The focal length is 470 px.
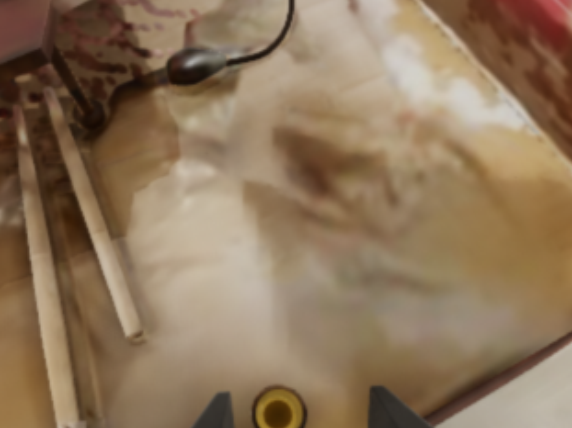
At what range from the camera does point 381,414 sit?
3.57 inches

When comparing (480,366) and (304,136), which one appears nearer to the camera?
(480,366)

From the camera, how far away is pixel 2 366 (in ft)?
0.482

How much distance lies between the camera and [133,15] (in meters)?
0.209

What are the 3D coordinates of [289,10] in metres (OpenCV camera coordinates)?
(0.001, -0.084, 0.207)

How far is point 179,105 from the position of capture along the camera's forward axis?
19.0cm

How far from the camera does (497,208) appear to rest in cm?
17.5

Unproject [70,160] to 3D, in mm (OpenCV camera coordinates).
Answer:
(-79, -19, 173)

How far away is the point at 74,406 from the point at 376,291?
104mm

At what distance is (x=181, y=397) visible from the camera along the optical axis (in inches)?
5.69

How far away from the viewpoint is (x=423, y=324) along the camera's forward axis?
0.513 feet

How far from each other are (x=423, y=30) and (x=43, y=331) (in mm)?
187

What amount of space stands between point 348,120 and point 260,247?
62 millimetres

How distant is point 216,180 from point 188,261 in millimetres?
33

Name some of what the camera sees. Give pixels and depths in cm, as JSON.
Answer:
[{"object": "long thin wooden rod", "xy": [43, 267], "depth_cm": 15.4}, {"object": "wooden handle", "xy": [107, 259], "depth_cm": 15.7}, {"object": "brass ferrule", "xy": [282, 412], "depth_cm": 14.0}]

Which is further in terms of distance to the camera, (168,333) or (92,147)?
(92,147)

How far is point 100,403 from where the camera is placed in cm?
14.3

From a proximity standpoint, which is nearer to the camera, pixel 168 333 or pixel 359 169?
pixel 168 333
